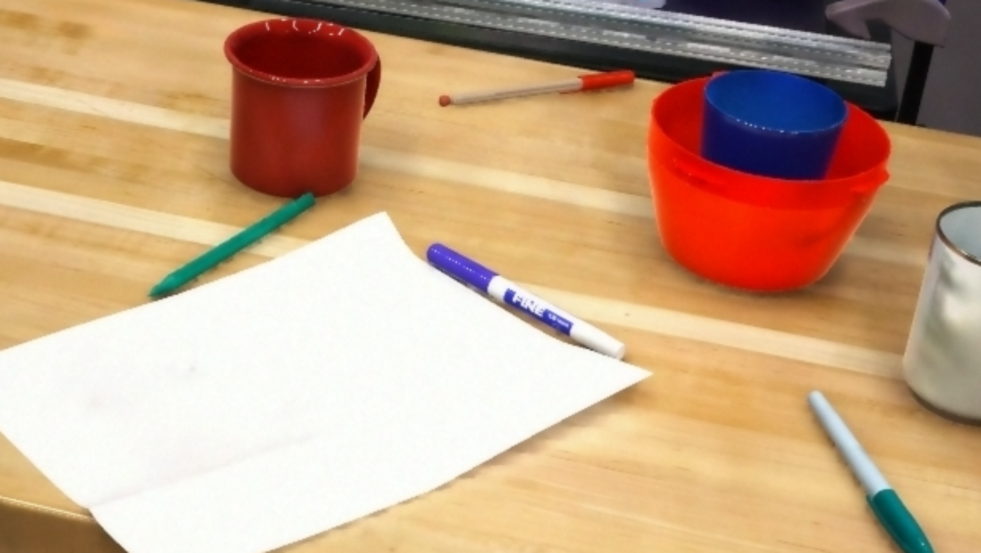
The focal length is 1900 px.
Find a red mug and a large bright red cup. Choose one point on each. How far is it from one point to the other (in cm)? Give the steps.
Red mug: pixel (293, 88), depth ≈ 109.7 cm
Large bright red cup: pixel (808, 217), depth ≈ 104.3 cm
Offset in the image plane ≈ 29.5 cm
Depth offset = 109.7 - 104.3 = 5.4 cm
Total distance = sqrt(offset in the image plane^2 + depth offset^2) = sqrt(29.5^2 + 5.4^2) = 30.0 cm
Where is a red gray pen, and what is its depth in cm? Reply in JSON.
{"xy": [454, 98], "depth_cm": 126.5}
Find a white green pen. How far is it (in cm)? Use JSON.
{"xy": [878, 483], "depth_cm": 92.1}
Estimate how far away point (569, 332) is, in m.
1.03
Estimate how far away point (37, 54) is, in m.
1.28
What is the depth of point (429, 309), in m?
1.04
